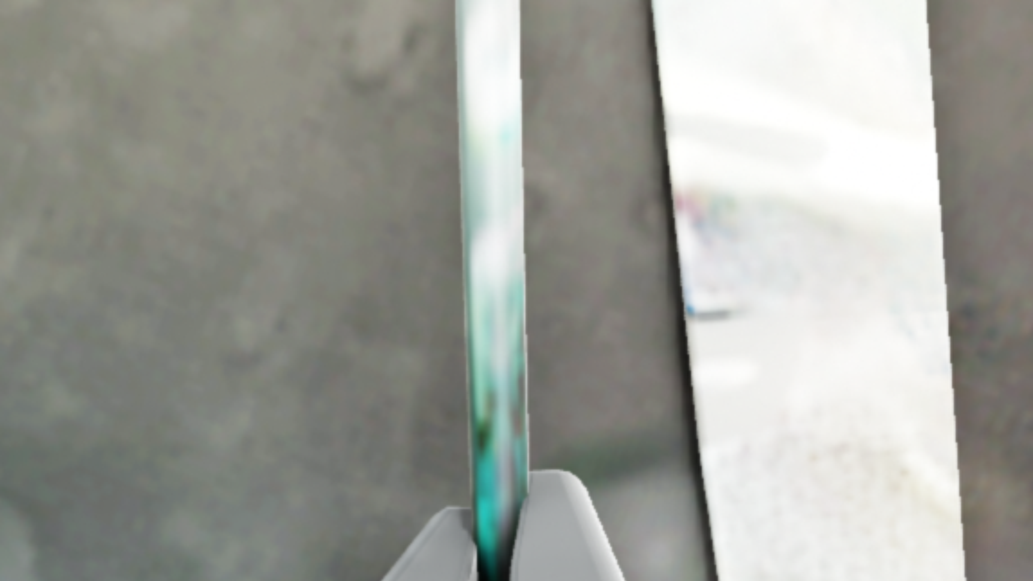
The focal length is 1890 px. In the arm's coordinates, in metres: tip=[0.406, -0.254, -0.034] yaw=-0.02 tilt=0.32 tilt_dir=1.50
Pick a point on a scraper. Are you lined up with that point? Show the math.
Scraper: pixel (859, 416)
Where the gripper would land: (533, 372)
Offset right in the image: about 0.028 m
Offset up in the image: about -0.003 m
Image right, in the arm's axes = (cos(yaw), sin(yaw)) = (cos(-0.02), sin(-0.02)) = (1.000, -0.020)
Image up, in the arm's axes = (-sin(yaw), cos(yaw)) = (0.020, 1.000)
Move = offset right * image right + offset up * image up = 0.028 * (1.000, -0.020) + (-0.003) * (0.020, 1.000) = (0.028, -0.004) m
New position = tip + move = (0.406, -0.254) + (0.028, -0.004) = (0.434, -0.258) m
Length of the move = sqrt(0.028^2 + (-0.004)^2) = 0.028 m
Lined up (within 0.02 m)? 0.028 >= 0.02, so no
